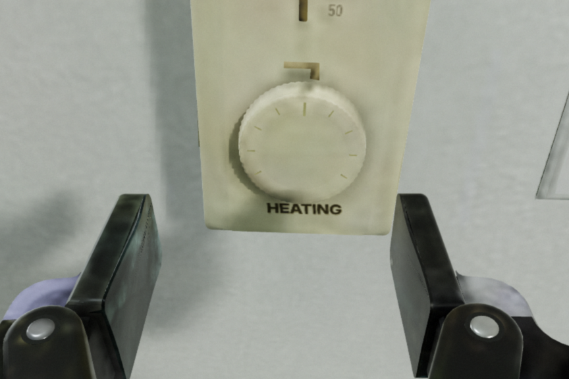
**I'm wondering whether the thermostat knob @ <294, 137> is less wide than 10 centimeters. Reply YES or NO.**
YES.

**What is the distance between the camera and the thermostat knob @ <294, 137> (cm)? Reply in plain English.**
Close to 16.5 centimeters.

